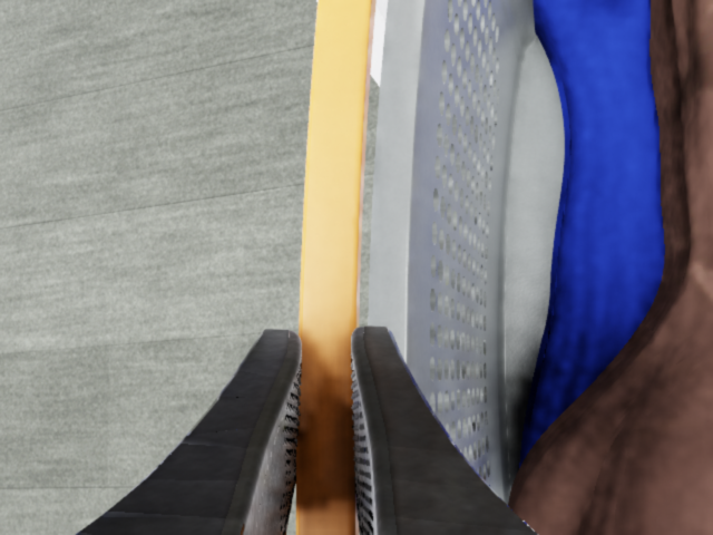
Question: distance camera point [204, 127]
Report lengths in centimetres. Number only.
Answer: 129.6

Question: What's the distance to point [518, 95] from the camera position, in centimetres? Number only.
Answer: 35.4

Question: How far back from the lens is point [130, 323], in centimetres? Number only.
Answer: 128.5

Question: What is the depth value of point [603, 207], in centimetres? Number only.
Answer: 31.5

